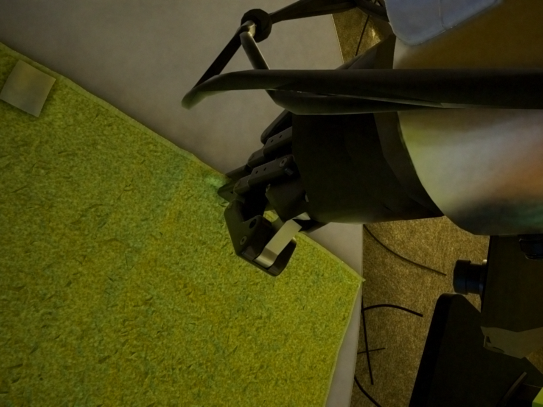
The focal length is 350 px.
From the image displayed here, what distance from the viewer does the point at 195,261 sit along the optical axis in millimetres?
267

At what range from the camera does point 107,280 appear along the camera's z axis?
23.4 centimetres

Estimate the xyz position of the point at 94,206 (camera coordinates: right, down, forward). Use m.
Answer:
(-0.119, 0.002, 0.234)

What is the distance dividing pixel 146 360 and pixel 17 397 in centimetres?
7.2

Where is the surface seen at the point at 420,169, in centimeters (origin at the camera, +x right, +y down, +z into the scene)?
(4.3, -1.0, 10.1)

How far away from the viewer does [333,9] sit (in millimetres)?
222

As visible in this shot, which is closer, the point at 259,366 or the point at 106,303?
the point at 106,303

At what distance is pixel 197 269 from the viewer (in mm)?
268

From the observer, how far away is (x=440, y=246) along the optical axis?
1707 mm

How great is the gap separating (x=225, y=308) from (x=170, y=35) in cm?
22.8

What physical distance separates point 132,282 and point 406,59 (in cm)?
21.8

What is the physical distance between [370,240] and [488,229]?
1.381 meters

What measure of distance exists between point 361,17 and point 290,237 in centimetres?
173.4

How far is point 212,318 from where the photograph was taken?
0.270 metres

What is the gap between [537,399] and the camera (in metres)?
0.436

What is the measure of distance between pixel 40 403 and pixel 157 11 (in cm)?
29.1

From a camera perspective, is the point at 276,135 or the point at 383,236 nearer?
the point at 276,135

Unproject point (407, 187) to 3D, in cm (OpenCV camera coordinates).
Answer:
(4.7, -0.6, 12.1)

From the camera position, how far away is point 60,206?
0.734 feet

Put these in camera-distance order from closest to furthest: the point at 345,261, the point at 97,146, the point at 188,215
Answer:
the point at 97,146 < the point at 188,215 < the point at 345,261

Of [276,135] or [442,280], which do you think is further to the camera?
[442,280]

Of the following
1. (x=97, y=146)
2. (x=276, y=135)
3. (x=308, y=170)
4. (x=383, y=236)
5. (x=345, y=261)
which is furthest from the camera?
(x=383, y=236)

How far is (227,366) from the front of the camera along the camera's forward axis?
27.2 centimetres
